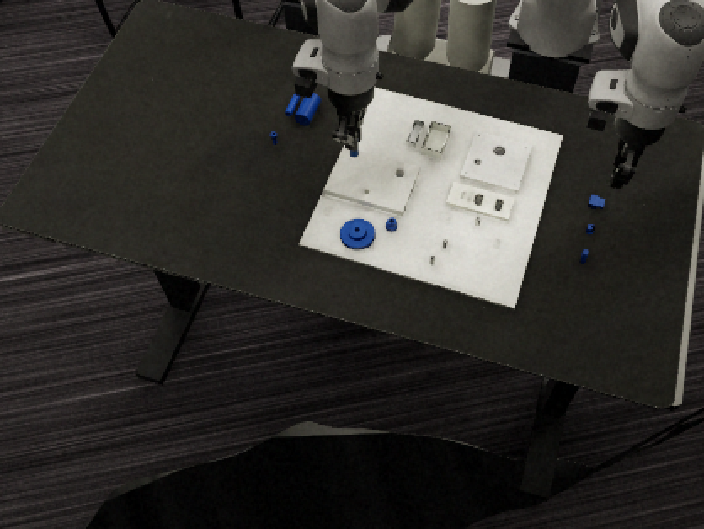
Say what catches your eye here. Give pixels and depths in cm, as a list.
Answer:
- white task board [443,211]: 138.7 cm
- large blue gear [359,238]: 134.4 cm

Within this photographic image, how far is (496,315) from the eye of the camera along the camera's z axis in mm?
1289

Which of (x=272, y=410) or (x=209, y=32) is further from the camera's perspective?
(x=272, y=410)

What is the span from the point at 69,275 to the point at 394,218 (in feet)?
3.94

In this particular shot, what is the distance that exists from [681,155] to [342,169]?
2.080ft

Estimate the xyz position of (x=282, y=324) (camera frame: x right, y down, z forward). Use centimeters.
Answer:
(-18.7, 16.0, 211.9)

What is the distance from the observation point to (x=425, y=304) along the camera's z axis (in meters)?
1.30

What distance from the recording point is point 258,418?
199.2cm

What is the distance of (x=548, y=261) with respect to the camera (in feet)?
4.38

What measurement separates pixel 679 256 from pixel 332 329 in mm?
1007

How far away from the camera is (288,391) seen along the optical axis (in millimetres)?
2024

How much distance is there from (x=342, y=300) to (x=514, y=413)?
848 mm

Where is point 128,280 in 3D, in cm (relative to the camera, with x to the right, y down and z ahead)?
(-61.8, 4.4, 220.1)

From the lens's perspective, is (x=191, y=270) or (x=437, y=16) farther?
(x=437, y=16)

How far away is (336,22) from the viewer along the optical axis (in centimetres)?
108.5

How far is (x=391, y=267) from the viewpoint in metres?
1.33

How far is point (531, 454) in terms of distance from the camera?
1893 millimetres
